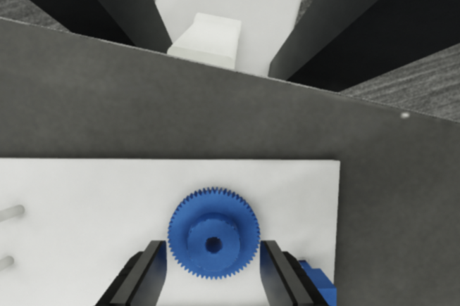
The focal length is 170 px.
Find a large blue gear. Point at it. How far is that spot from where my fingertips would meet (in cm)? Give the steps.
Where the fingertips would meet: at (213, 261), depth ≈ 8.8 cm
Large blue gear: at (198, 228), depth ≈ 10.4 cm
Ahead = object depth − fingertip depth = 10.4 − 8.8 = 1.6 cm
Right of the fingertips ≈ -0.9 cm
Down from the fingertips ≈ -0.9 cm
Straight-line distance = √(ahead² + right² + down²) = √(1.6² + (-0.9)² + (-0.9)²) = 2.0 cm
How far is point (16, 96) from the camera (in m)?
0.126
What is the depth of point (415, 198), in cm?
13.0
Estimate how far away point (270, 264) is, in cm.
7.4
